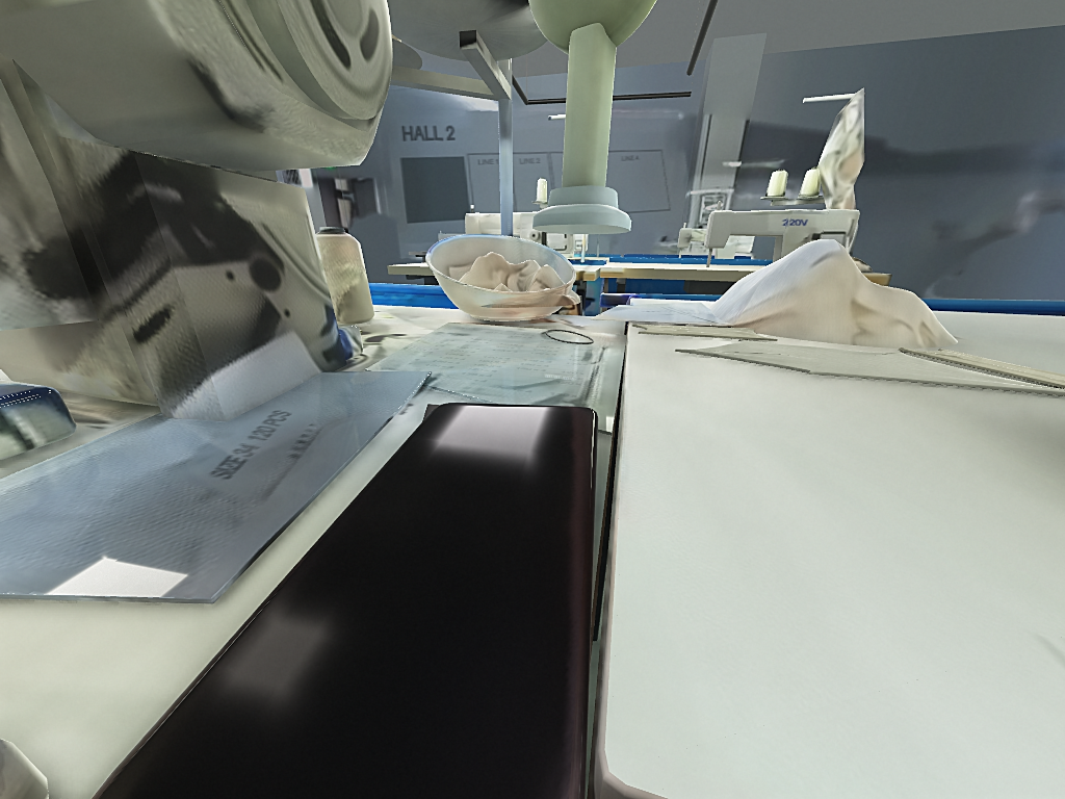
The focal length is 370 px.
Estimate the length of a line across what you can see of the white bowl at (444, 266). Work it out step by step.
Actual span ≈ 15.9 cm
Opposite edges: (433, 273), (573, 282)
Apparent span = √((573 − 433)² + (282 − 273)²) = 140 px
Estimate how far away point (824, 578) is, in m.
0.083
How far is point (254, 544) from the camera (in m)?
0.110
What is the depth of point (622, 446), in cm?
13.6
